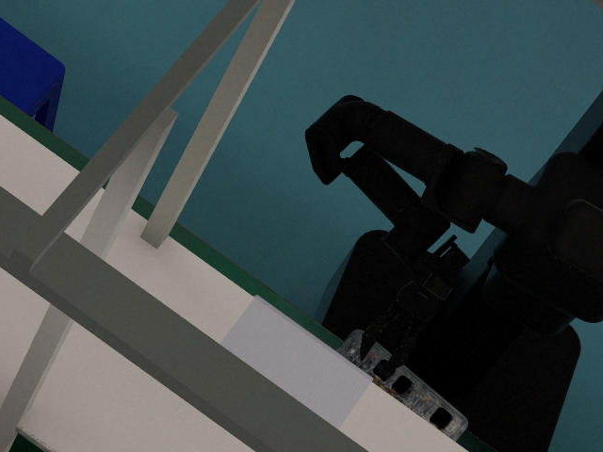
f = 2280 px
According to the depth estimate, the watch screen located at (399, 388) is 4.47 m from the camera.
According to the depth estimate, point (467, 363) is 4.97 m from the camera.
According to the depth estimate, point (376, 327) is 4.41 m from the camera.
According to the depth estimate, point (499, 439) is 5.04 m from the camera.
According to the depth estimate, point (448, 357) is 4.98 m from the camera.
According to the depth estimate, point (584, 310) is 4.32 m from the camera.
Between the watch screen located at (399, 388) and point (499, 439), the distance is 0.64 m.
